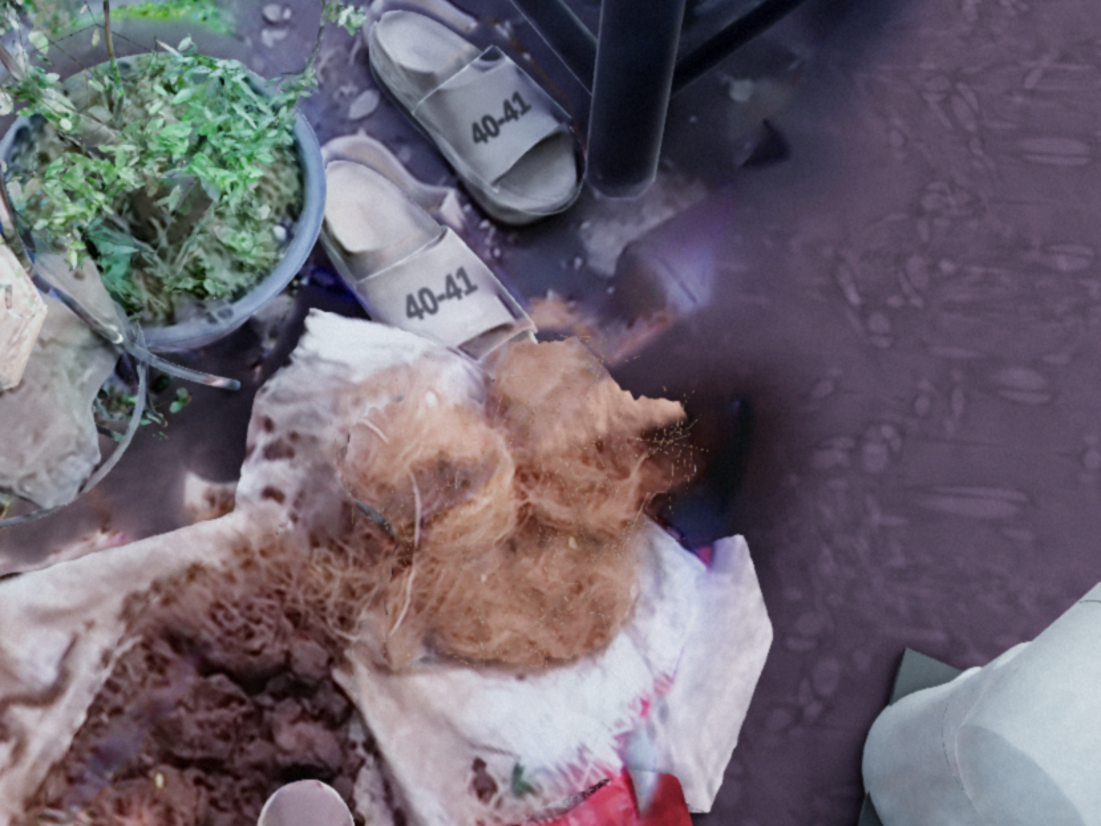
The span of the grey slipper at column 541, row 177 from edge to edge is 11 centimeters.
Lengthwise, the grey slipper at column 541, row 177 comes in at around 28 centimeters.
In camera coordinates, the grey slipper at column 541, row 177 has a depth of 138 centimeters.
